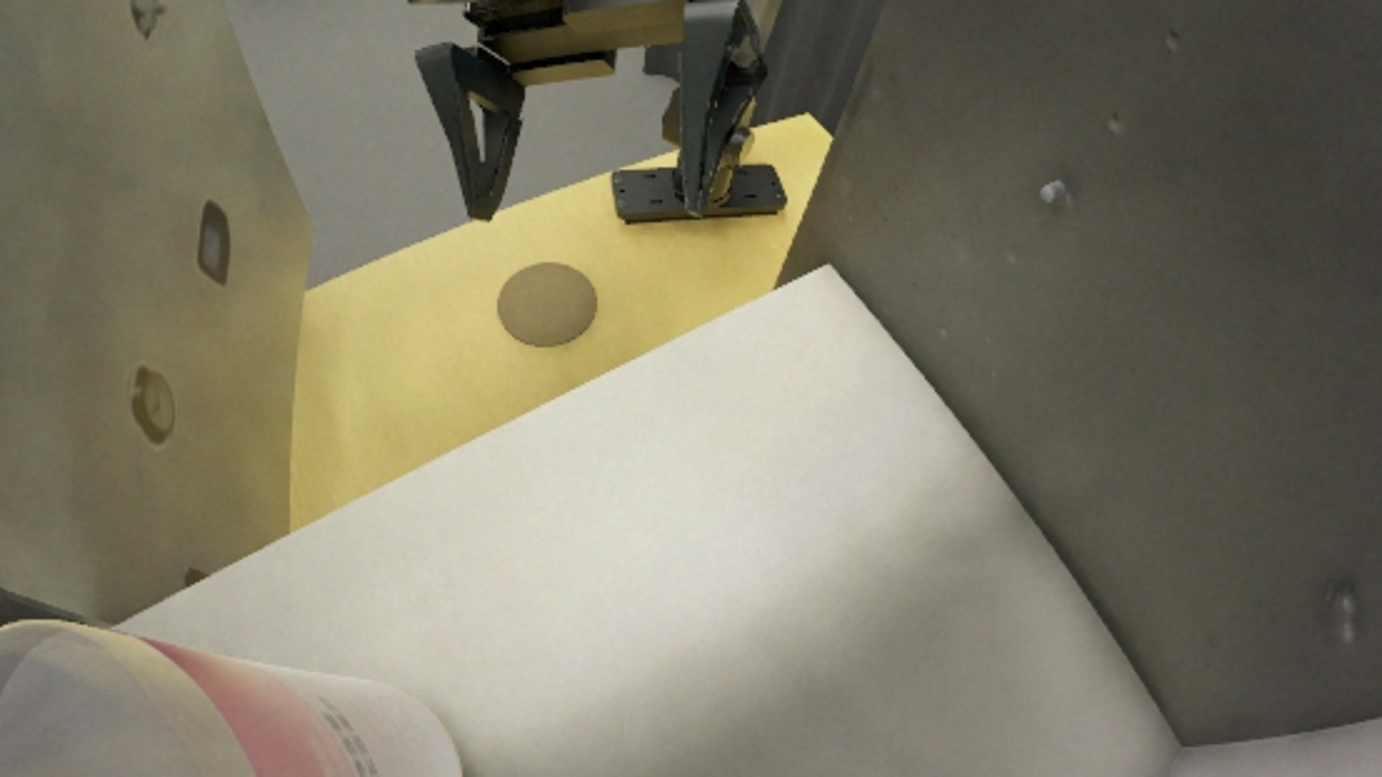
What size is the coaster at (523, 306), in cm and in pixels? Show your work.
Real span ≈ 10.2 cm
Edges: (497, 304), (597, 304)
Span in the image = 597 − 497 = 100 px
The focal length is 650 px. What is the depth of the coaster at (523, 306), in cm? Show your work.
Distance from the camera = focal length × real span / span in the image = 650 × 10.2 / 100 = 66.3 cm
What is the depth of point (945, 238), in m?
0.217
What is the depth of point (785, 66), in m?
1.529
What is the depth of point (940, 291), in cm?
23.1
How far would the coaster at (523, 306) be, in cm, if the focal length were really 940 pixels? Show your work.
Distance from the camera = focal length × real span / span in the image = 940 × 10.2 / 100 = 95.9 cm
